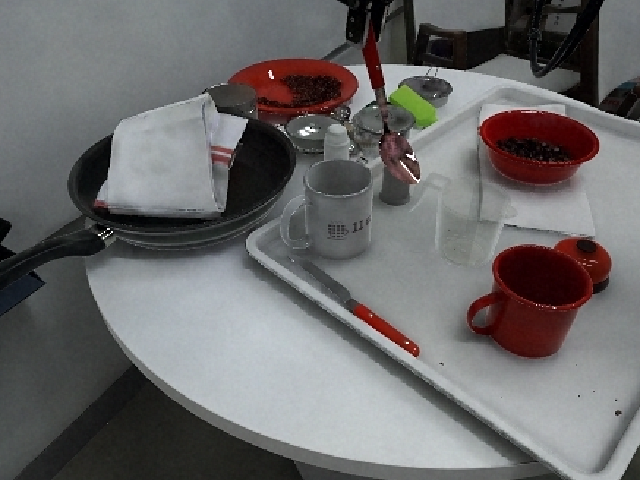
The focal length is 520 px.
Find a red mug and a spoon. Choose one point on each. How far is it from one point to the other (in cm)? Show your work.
Red mug: pixel (533, 289), depth: about 56.6 cm
Spoon: pixel (391, 145), depth: about 55.2 cm
Offset across the image: about 21.8 cm
Depth offset = 56.6 - 55.2 = 1.4 cm
Distance = sqrt(offset across the image^2 + depth offset^2) = sqrt(21.8^2 + 1.4^2) = 21.8 cm
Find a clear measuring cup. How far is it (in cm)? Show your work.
Pixel: (478, 208)
Edge pixels: (414, 187), (497, 239)
Span in pixels = sqrt((497 - 414)^2 + (239 - 187)^2) = 98 px
Real span: about 11.6 cm
Depth = focal length * real span / span in pixels = 520 * 11.6 / 98 = 61.6 cm
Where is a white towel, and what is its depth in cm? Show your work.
Pixel: (142, 180)
Edge pixels: (113, 141), (228, 170)
Span in pixels = sqrt((228 - 113)^2 + (170 - 141)^2) = 119 px
Real span: about 17.0 cm
Depth = focal length * real span / span in pixels = 520 * 17.0 / 119 = 74.3 cm
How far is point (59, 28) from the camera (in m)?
0.855
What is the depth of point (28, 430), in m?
1.077
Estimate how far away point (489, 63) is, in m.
2.079
